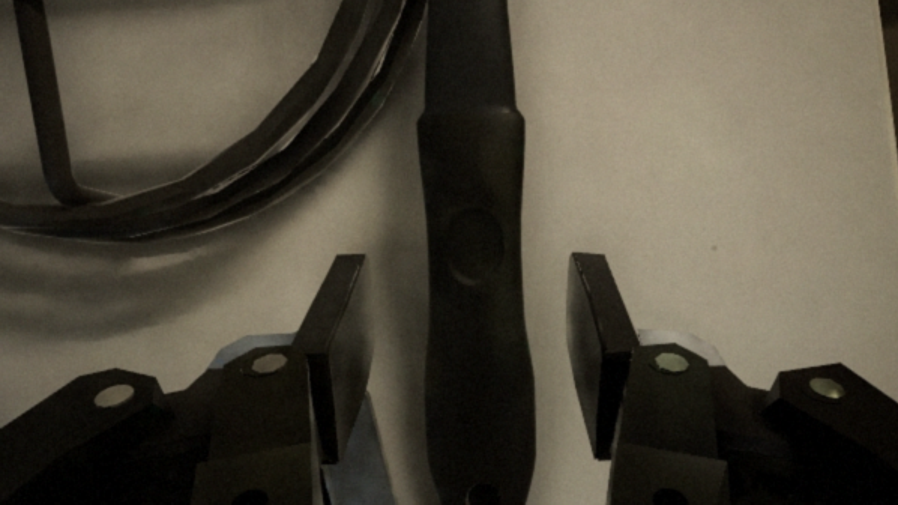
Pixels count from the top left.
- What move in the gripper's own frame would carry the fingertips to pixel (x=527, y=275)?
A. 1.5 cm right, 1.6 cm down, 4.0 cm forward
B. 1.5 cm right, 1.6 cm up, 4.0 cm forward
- A. 1.5 cm right, 1.6 cm down, 4.0 cm forward
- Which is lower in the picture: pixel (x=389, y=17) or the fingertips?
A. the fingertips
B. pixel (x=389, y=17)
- A. the fingertips
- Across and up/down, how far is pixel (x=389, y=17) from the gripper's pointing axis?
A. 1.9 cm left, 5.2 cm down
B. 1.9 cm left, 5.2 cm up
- B. 1.9 cm left, 5.2 cm up
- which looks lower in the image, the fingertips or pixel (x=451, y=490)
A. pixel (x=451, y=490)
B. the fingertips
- A. pixel (x=451, y=490)
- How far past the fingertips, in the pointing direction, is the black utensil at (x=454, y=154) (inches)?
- 0.6 in
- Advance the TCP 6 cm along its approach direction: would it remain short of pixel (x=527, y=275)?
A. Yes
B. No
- B. No
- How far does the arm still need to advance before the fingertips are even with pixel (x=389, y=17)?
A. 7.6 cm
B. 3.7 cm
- B. 3.7 cm
